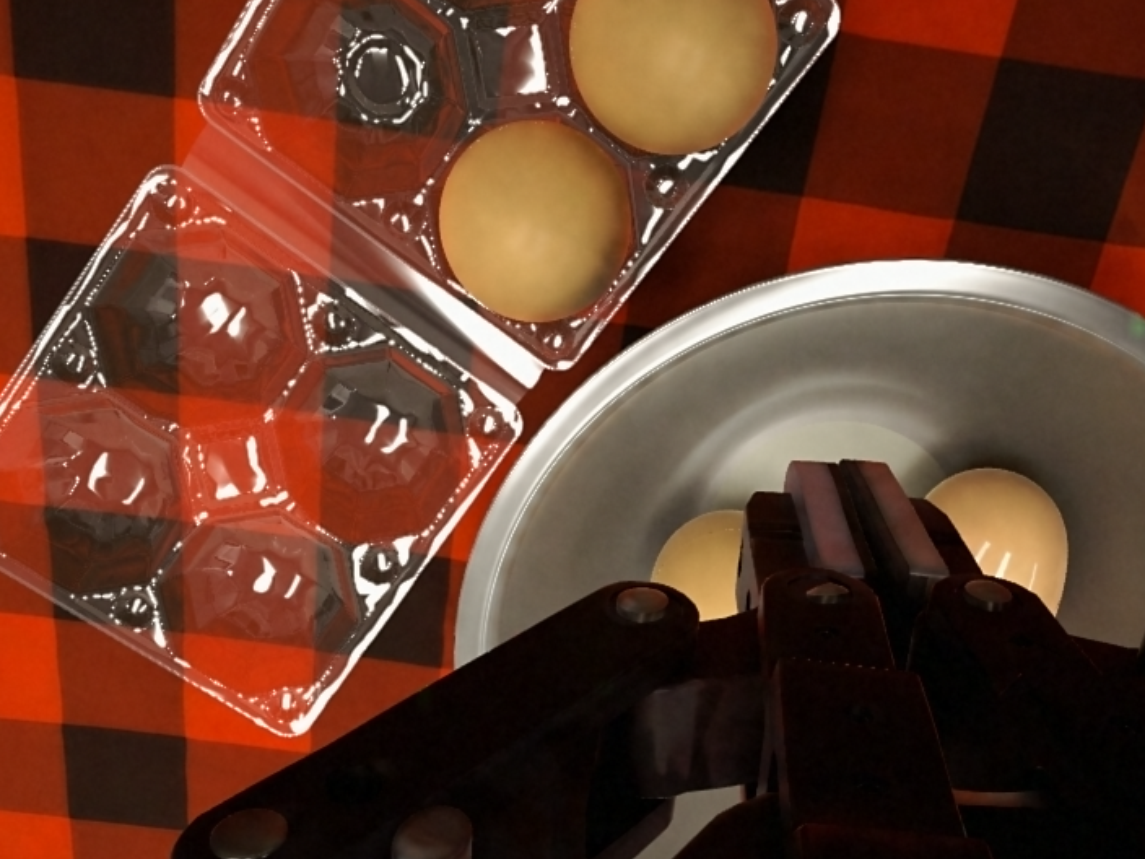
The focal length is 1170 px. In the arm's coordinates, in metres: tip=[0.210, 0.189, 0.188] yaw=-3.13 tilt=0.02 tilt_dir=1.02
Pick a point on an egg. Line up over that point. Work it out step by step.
Egg: at (682, 69)
Going straight down, the gripper lands at: (759, 327)
Gap right in the image ≈ -0.022 m
Gap up in the image ≈ 0.053 m
Image right, in the arm's axes = (cos(yaw), sin(yaw)) = (cos(-3.13), sin(-3.13)) = (-1.000, -0.012)
Image up, in the arm's axes = (-sin(yaw), cos(yaw)) = (0.012, -1.000)
Move = gap right * image right + gap up * image up = -0.022 * (-1.000, -0.012) + 0.053 * (0.012, -1.000) = (0.023, -0.053) m
Goal = tip + move = (0.210, 0.189) + (0.023, -0.053) = (0.233, 0.136) m
Distance to move = sqrt(0.023^2 + (-0.053)^2) = 0.058 m
Lined up already (within 0.02 m)? 0.058 >= 0.02, so no
